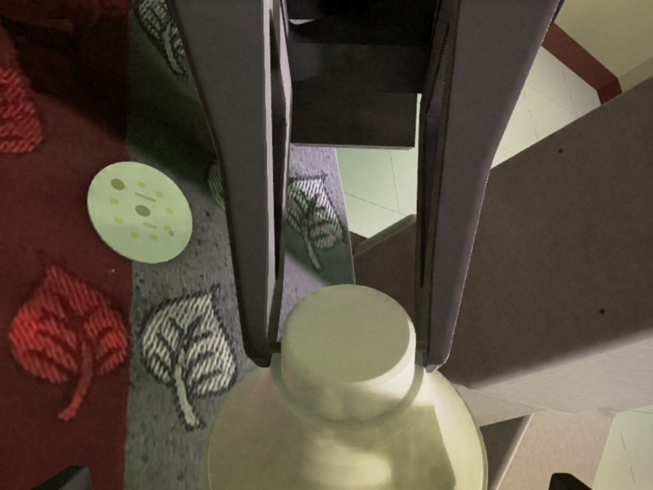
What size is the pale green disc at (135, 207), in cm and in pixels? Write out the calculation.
True size: about 5.5 cm
Edges: (99, 172), (180, 252)
Size in the image = sqrt((180 - 99)^2 + (252 - 172)^2) = 114 px
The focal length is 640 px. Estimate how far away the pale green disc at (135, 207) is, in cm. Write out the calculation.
Depth = focal length * true size / size in the image = 640 * 5.5 / 114 = 30.9 cm
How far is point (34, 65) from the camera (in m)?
0.316
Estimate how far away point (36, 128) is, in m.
0.303
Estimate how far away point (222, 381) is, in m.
0.310
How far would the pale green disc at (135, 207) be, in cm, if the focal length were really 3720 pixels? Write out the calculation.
Depth = focal length * true size / size in the image = 3720 * 5.5 / 114 = 179.5 cm
